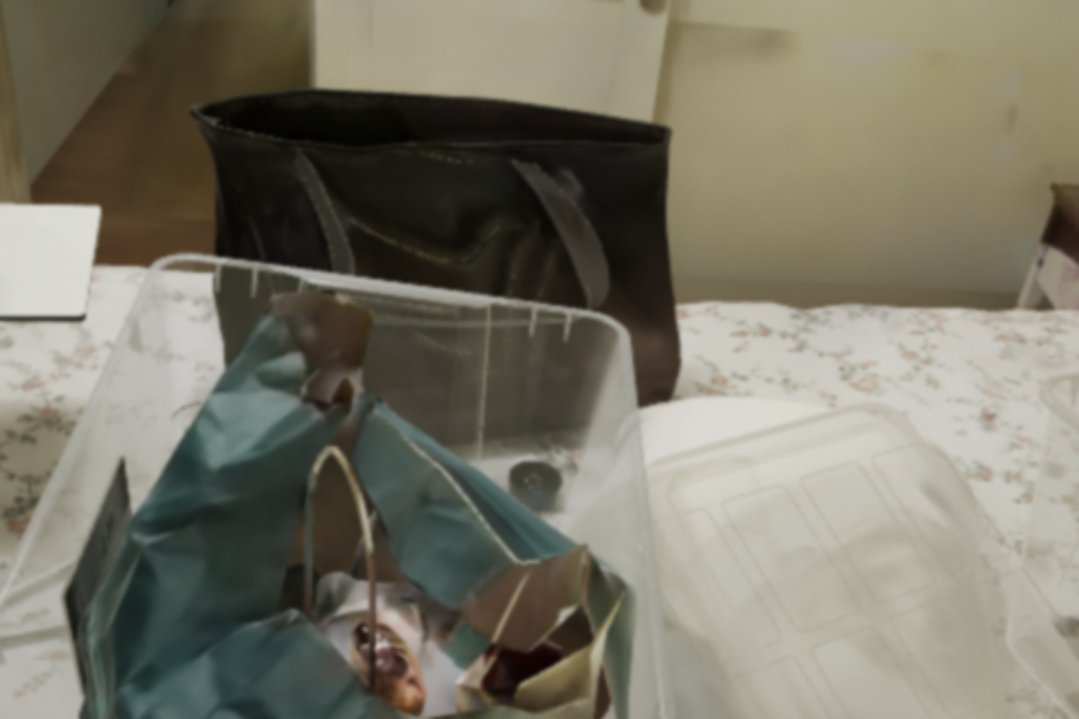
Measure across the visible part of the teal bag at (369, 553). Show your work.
Physical size ~ 28.3 cm
Opposite edges: (125, 534), (621, 573)
Size in the image = sqrt((621 - 125)**2 + (573 - 534)**2) = 498 px
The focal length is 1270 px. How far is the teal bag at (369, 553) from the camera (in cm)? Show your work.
Depth = focal length * physical size / size in the image = 1270 * 28.3 / 498 = 72.2 cm
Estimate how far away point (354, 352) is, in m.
0.803
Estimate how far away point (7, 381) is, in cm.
130.9
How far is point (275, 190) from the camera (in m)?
1.206
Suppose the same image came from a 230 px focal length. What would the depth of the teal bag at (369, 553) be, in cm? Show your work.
Depth = focal length * physical size / size in the image = 230 * 28.3 / 498 = 13.1 cm
